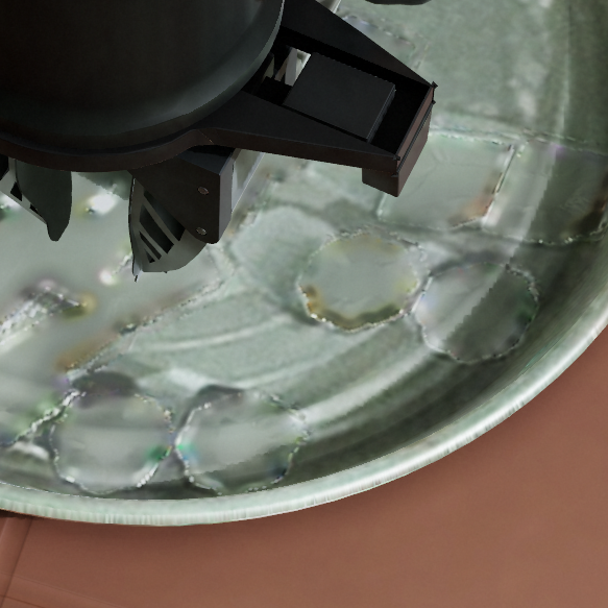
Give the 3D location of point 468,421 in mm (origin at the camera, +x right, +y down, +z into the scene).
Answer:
(40, 28, 750)

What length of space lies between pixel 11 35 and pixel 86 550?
19.2cm

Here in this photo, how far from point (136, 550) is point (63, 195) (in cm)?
9.1

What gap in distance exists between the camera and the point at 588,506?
0.770 m

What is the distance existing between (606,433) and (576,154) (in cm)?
8.1

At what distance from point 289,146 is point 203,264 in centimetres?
17.0

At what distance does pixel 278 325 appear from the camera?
78.8 cm

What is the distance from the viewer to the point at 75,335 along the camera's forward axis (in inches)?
30.79

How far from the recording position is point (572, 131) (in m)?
0.822

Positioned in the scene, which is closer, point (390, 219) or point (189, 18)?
point (189, 18)

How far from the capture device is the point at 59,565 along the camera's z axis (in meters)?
0.752

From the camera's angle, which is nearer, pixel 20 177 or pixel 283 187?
pixel 20 177

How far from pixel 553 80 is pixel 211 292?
113 mm

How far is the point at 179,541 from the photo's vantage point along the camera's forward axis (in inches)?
29.82

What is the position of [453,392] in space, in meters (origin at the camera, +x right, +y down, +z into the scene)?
(0.037, 0.022, 0.781)

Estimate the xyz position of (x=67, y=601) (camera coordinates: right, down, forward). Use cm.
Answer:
(-5.7, 7.1, 74.8)

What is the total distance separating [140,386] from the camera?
2.547ft

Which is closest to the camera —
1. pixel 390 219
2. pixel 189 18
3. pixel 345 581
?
pixel 189 18

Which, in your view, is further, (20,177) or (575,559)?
(575,559)

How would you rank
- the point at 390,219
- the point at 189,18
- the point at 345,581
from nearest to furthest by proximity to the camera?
the point at 189,18 < the point at 345,581 < the point at 390,219

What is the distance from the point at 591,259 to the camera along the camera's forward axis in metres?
0.800

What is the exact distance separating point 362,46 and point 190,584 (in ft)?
0.560

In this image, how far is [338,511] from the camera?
765 mm
